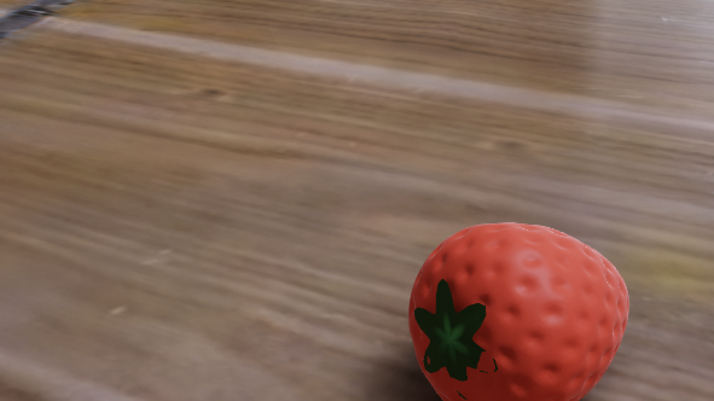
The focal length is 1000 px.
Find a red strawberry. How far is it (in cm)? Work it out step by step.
Position in the image: (489, 308)
Edge pixels: (417, 276), (605, 370)
Apparent size = √((605 − 417)² + (370 − 276)²) = 210 px
Actual size ≈ 4.1 cm
Distance = focal length × actual size / apparent size = 1000 × 4.1 / 210 = 19.5 cm
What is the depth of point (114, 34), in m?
0.417
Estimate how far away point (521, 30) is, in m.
0.387
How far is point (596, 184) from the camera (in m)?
0.287
